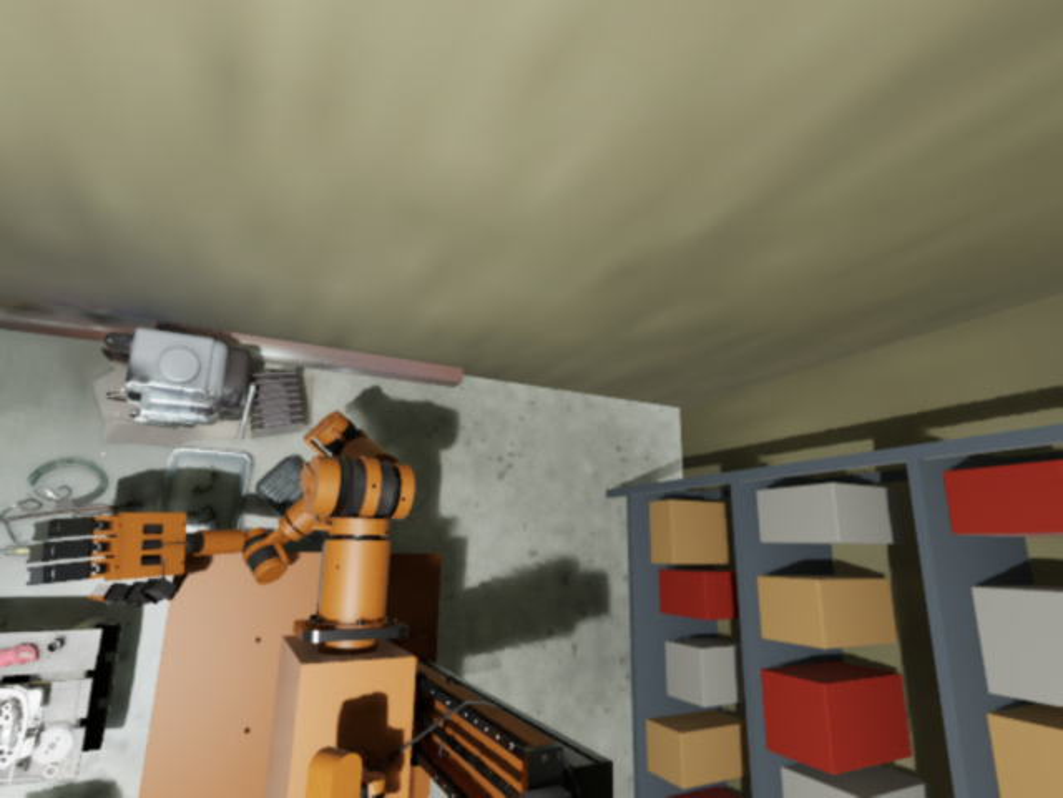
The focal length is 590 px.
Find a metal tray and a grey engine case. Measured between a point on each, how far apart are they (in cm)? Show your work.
Metal tray: at (188, 469), depth ≈ 162.4 cm
Grey engine case: at (198, 383), depth ≈ 145.0 cm
Gap across the image ≈ 26.5 cm
Depth gap = 162.4 - 145.0 = 17.4 cm
Straight-line distance = sqrt(gap across the image^2 + depth gap^2) = sqrt(26.5^2 + 17.4^2) = 31.7 cm
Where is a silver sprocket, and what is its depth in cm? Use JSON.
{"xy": [55, 757], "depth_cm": 113.2}
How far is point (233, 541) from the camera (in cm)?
122.4
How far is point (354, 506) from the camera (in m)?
0.94
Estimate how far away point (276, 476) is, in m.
1.66
